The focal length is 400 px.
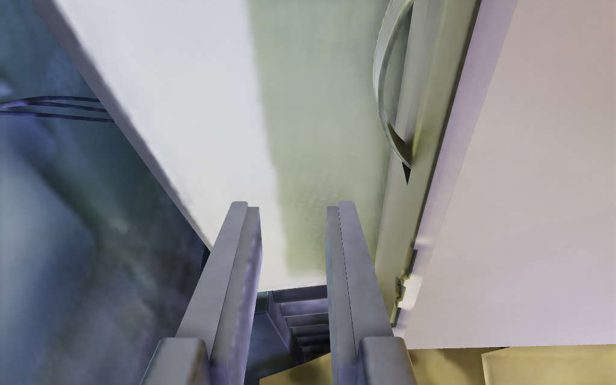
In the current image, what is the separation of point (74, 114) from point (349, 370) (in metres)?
0.789

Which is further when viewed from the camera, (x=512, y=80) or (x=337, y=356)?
(x=512, y=80)

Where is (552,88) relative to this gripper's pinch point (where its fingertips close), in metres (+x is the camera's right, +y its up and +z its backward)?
(0.084, 0.045, -0.020)

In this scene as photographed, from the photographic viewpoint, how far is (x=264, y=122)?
227 millimetres

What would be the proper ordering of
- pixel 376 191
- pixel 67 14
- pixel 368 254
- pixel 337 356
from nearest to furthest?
1. pixel 337 356
2. pixel 368 254
3. pixel 67 14
4. pixel 376 191

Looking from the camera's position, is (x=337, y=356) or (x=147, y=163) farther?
(x=147, y=163)

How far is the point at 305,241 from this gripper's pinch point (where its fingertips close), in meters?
0.203

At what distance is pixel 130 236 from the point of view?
32.48 inches

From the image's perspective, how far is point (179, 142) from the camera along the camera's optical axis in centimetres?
23.7

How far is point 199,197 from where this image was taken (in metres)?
0.272

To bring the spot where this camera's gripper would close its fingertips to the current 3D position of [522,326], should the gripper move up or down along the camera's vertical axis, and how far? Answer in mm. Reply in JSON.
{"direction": "down", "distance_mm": 79}

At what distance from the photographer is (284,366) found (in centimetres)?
45.6

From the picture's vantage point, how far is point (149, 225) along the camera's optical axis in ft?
2.967

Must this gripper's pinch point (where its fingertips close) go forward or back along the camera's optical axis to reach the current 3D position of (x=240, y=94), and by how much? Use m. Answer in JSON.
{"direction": "forward", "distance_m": 0.102}

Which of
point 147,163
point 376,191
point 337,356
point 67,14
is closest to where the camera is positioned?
point 337,356

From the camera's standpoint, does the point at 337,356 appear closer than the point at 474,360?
Yes

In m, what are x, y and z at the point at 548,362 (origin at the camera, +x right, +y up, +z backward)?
(0.189, -0.133, -0.311)

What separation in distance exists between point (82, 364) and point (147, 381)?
2.392 feet

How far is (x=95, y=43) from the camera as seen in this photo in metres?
0.191

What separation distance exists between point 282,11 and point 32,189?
0.582 m

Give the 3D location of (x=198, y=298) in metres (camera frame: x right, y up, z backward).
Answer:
(-0.021, -0.020, -0.076)

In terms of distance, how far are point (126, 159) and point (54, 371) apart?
0.426 meters

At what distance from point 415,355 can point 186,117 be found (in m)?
0.284

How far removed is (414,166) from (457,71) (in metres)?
0.065

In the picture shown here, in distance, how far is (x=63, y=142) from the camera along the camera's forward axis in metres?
0.673

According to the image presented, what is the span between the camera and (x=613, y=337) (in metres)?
0.281

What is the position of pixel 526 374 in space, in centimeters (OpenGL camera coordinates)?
(17.2, -14.3, -31.3)
